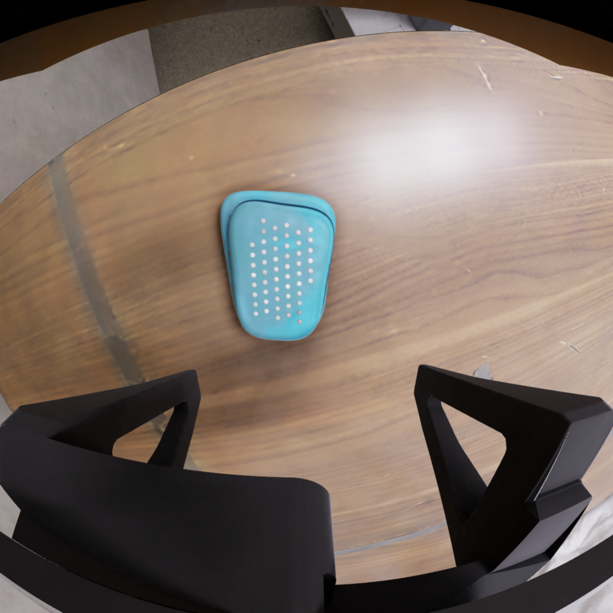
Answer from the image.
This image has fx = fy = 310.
[request] Estimate depth: the teal case at 275,265. I need it in cm. Answer in JSON.
[reply] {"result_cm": 16.8}
[request] How far back from the lens is the spot at pixel 426,510 in cm? Answer in JSON.
[reply] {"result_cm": 27.3}
[request] The spot at pixel 460,542 from the teal case at 275,265, distance in cm? Answer in JSON.
[reply] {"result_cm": 15.2}
[request] Straight-line distance, the spot at pixel 261,391 to the spot at pixel 110,530 in cm? Answer in JSON.
[reply] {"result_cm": 19.3}
[request] I want to know how far the spot at pixel 469,391 is from the spot at pixel 423,291. I need it in cm. Answer in JSON.
[reply] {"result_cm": 12.9}
